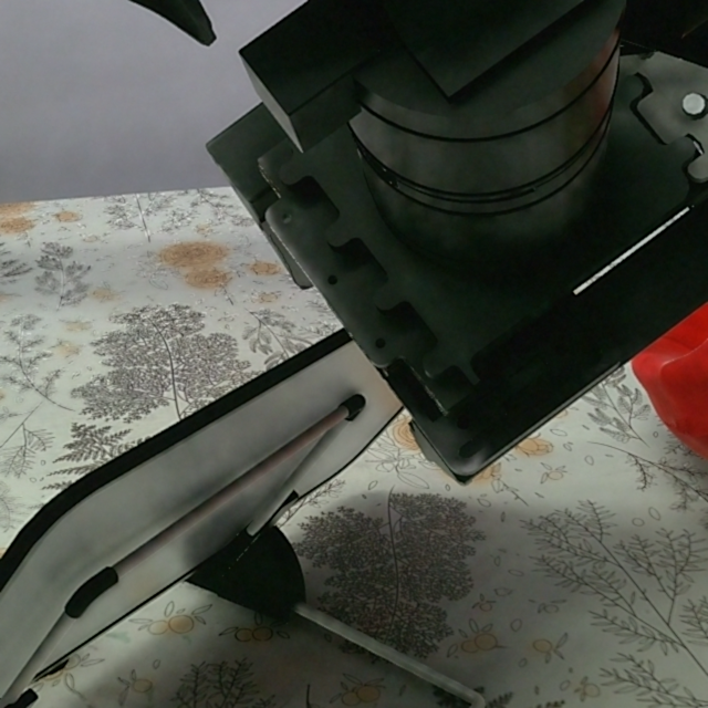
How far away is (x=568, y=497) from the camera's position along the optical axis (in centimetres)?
77.9

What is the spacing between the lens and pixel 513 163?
0.993 feet

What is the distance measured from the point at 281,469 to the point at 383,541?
126 millimetres

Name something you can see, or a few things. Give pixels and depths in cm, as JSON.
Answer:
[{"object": "whiteboard stand", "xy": [241, 569], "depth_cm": 69.5}]

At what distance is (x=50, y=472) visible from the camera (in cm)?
81.1

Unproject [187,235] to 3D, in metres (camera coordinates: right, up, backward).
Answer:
(-0.114, 0.081, -1.084)

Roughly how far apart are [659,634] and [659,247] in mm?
324

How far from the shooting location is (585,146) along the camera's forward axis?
317mm

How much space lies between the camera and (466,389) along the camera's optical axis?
1.238 ft

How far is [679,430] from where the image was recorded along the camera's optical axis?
73.7cm

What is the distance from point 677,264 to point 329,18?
0.148m

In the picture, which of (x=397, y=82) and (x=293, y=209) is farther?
(x=293, y=209)

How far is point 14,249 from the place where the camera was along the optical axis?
1.069 m

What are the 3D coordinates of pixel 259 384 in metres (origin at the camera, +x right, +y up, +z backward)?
(-0.029, -0.009, -0.483)

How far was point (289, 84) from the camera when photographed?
0.279 metres

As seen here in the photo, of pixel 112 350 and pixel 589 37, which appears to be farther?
pixel 112 350

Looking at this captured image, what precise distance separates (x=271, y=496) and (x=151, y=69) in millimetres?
576

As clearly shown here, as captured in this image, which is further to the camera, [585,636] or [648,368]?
[648,368]
